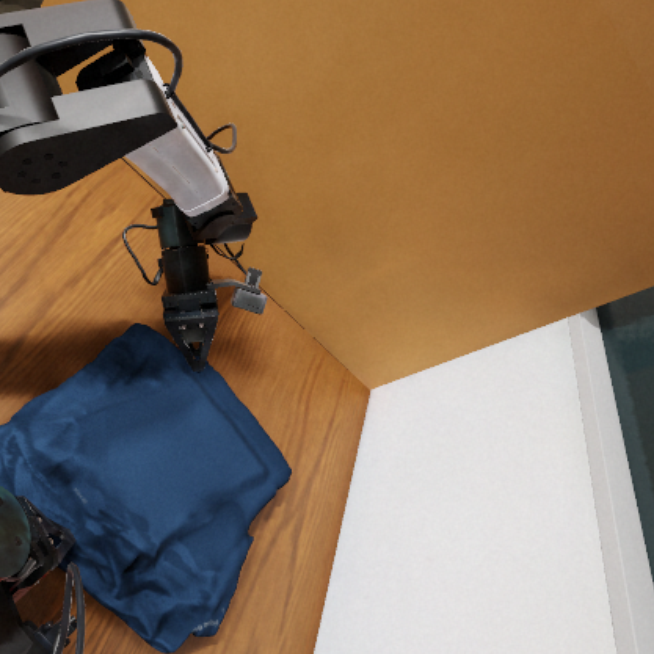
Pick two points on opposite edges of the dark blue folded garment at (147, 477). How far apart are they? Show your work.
Actual size ~ 28.5 cm
Edge pixels: (46, 392), (245, 559)
Apparent size = sqrt((245 - 46)**2 + (559 - 392)**2) = 260 px
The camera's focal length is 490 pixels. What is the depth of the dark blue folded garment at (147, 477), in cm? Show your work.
Distance from the camera = focal length * actual size / apparent size = 490 * 28.5 / 260 = 53.7 cm
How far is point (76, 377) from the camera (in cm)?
52.6
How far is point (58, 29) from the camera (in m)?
0.315
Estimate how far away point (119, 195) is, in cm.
74.2
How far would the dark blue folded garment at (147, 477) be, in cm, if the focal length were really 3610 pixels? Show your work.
Distance from the camera = focal length * actual size / apparent size = 3610 * 28.5 / 260 = 395.7 cm
